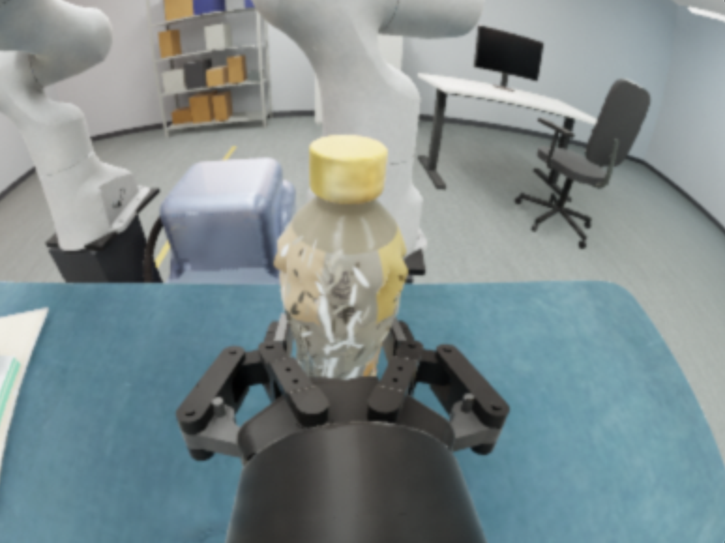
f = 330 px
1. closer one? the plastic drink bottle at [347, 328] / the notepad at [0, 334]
The plastic drink bottle, by the look of it.
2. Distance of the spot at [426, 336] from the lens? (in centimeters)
I'd say 35.4 cm.
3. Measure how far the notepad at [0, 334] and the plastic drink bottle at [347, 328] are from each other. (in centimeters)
Roughly 50.8 cm in a straight line.
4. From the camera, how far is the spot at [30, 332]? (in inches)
10.8 in from the camera.
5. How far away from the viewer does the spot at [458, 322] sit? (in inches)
The camera is 14.6 in from the spot at [458, 322].
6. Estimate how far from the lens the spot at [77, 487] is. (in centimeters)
17.2 cm, roughly.
